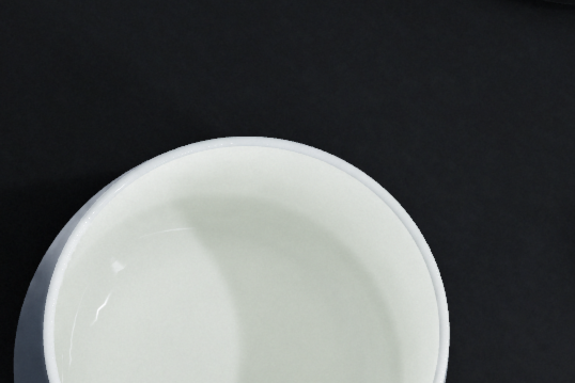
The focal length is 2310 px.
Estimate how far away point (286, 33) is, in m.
0.556
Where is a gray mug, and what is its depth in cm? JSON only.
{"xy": [153, 365], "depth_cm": 53.3}
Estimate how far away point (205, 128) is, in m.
0.550
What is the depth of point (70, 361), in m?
0.529
